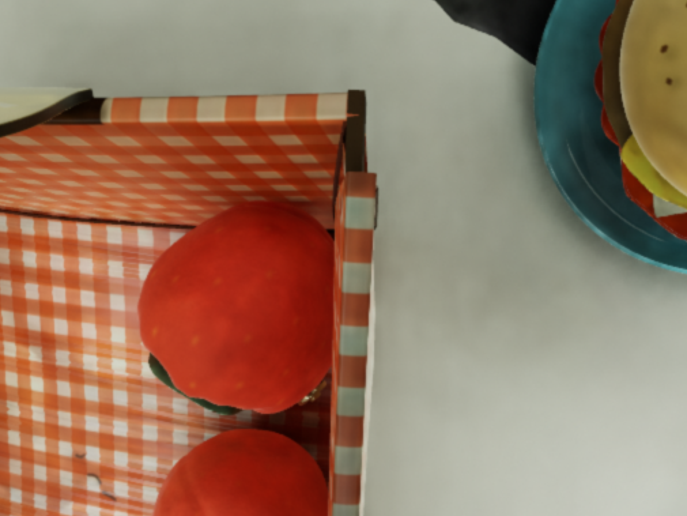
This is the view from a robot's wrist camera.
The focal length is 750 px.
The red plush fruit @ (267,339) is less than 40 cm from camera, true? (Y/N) Y
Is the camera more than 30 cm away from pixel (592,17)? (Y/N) N
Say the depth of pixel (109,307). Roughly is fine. Roughly 24 cm
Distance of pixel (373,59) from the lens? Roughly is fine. Roughly 22 cm
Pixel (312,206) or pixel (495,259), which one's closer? Pixel (312,206)
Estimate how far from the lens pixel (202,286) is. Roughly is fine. Roughly 17 cm
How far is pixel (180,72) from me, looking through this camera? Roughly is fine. Roughly 23 cm
